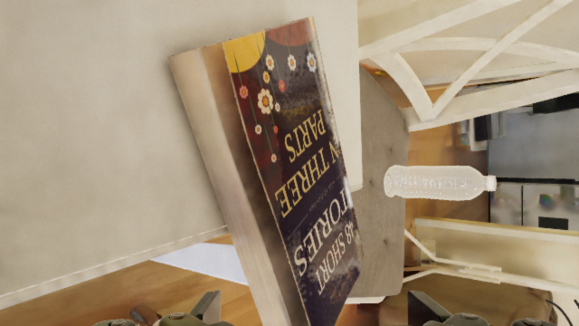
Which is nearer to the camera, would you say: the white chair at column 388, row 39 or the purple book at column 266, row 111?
It looks like the purple book is nearer.
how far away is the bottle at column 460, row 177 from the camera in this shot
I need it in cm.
That's 66.0 cm.
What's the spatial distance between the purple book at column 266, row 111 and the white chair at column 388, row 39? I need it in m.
About 0.431 m, straight-line.
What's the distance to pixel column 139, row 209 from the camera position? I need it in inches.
Roughly 7.1 in.
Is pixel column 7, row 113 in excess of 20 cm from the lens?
No
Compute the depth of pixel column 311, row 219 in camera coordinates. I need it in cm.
It's 22.9 cm away.
